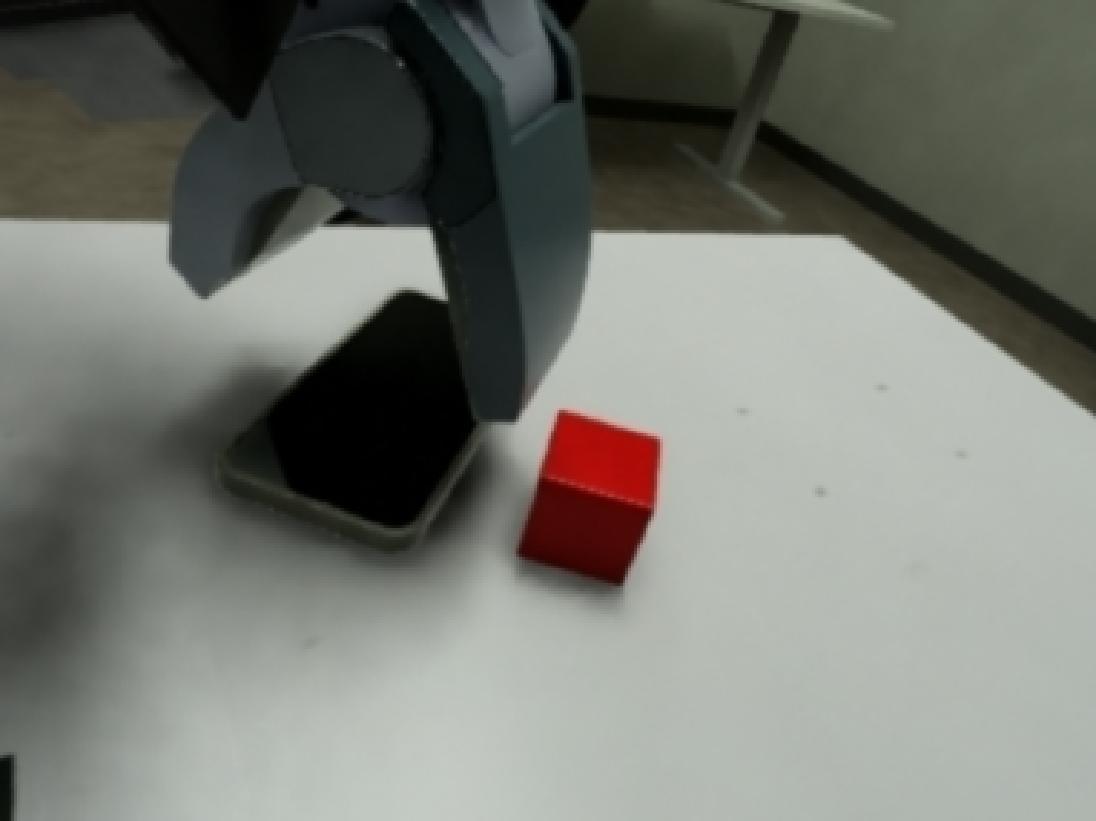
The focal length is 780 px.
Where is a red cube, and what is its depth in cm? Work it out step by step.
Location: (606, 498)
Edge pixels: (573, 570), (616, 425)
Span in the image = √((616 − 573)² + (570 − 425)²) = 151 px
Actual span ≈ 5.4 cm
Depth = focal length × actual span ÷ span in the image = 780 × 5.4 ÷ 151 = 27.9 cm
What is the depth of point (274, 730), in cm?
20.9
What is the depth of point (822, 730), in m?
0.25
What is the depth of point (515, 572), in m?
0.27
